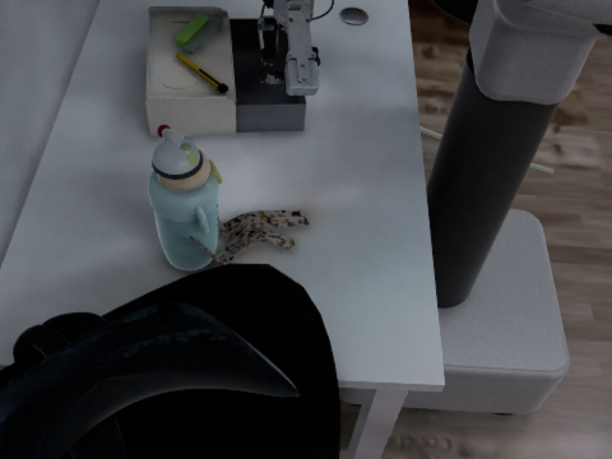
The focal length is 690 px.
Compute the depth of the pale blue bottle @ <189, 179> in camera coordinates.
About 32.9 inches
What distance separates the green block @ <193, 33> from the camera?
About 45.7 inches
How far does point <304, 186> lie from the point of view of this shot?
About 42.9 inches
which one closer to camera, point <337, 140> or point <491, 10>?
Point <491, 10>
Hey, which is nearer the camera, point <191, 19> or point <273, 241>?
Point <273, 241>
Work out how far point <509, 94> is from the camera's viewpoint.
About 41.0 inches
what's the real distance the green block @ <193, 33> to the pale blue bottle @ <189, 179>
About 16.6 inches
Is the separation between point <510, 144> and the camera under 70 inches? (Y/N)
Y
